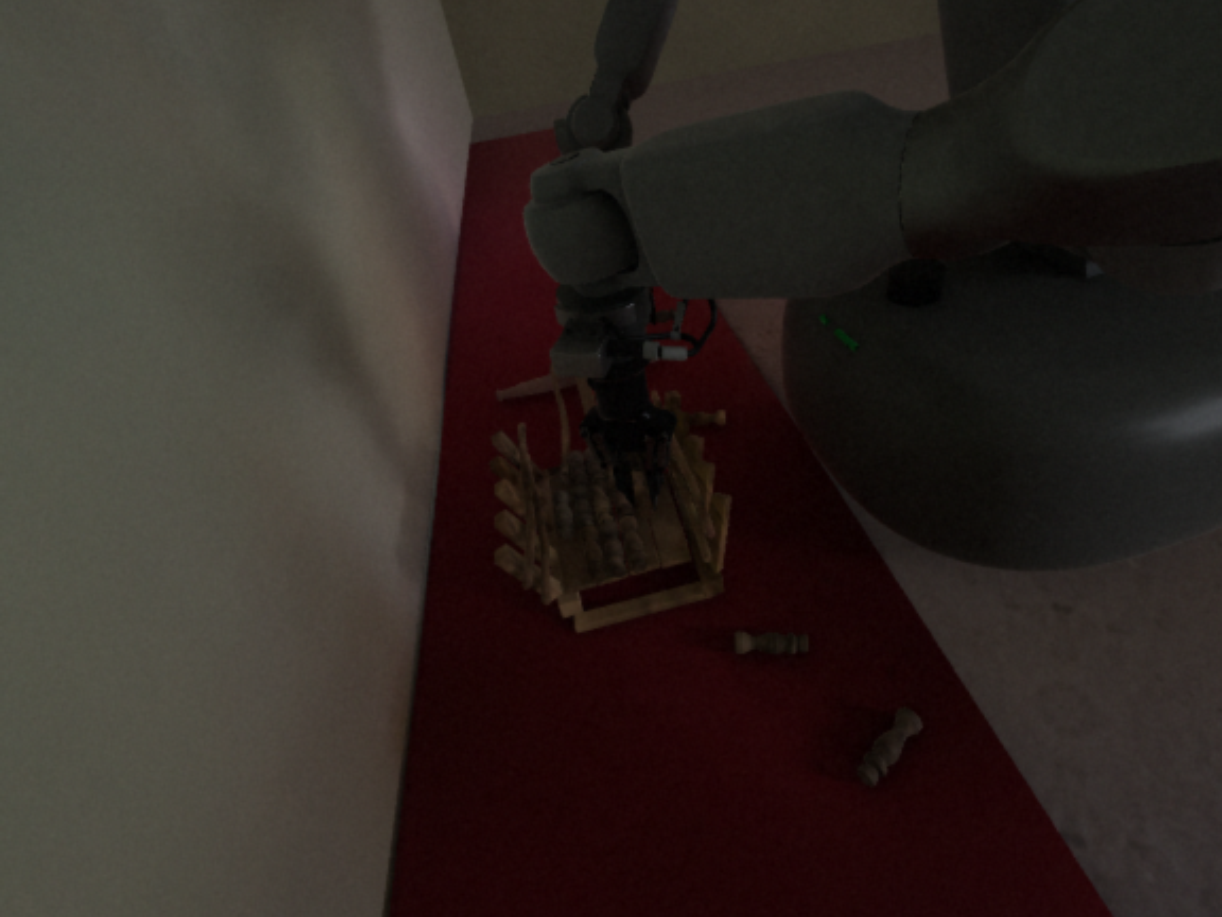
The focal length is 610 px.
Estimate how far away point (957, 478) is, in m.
0.59
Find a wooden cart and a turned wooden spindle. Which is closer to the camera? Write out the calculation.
Wooden cart: at (529, 497), depth ≈ 72.3 cm
Turned wooden spindle: at (883, 746), depth ≈ 54.7 cm
Depths: 54.7 < 72.3
Answer: turned wooden spindle
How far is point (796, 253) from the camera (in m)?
0.34
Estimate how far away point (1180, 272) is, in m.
0.26
